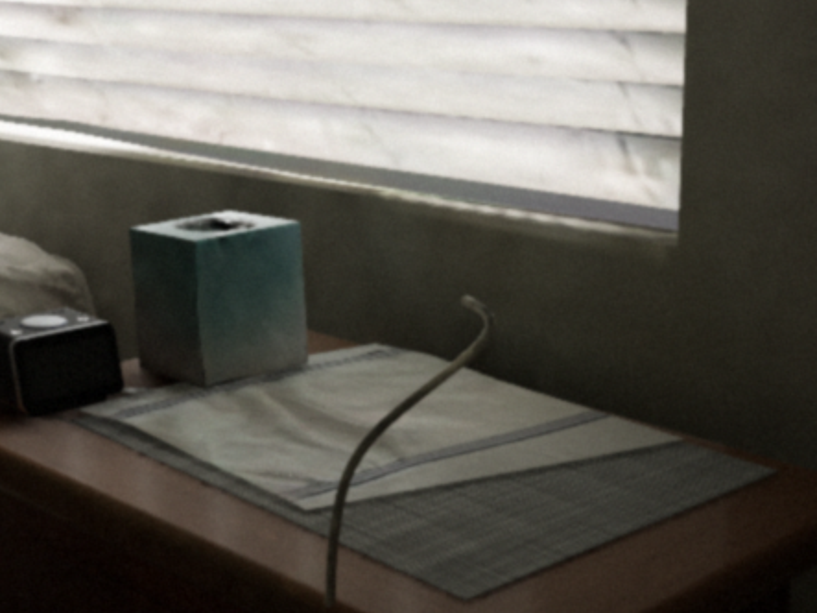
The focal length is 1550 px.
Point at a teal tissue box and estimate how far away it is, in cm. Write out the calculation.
Location: (222, 325)
Opposite edges: (134, 306), (304, 293)
Apparent size = √((304 - 134)² + (306 - 293)²) = 170 px
Physical size ≈ 15.4 cm
Depth = focal length × physical size / apparent size = 1550 × 15.4 / 170 = 140.4 cm
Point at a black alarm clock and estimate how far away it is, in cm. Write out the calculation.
Location: (58, 349)
Opposite edges: (36, 313), (55, 413)
Apparent size = √((55 - 36)² + (413 - 313)²) = 102 px
Physical size ≈ 9.0 cm
Depth = focal length × physical size / apparent size = 1550 × 9.0 / 102 = 136.8 cm
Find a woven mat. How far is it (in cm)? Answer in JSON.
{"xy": [513, 530], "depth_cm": 103.0}
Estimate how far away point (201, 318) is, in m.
1.32
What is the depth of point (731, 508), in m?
1.07
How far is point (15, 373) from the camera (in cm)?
126.1
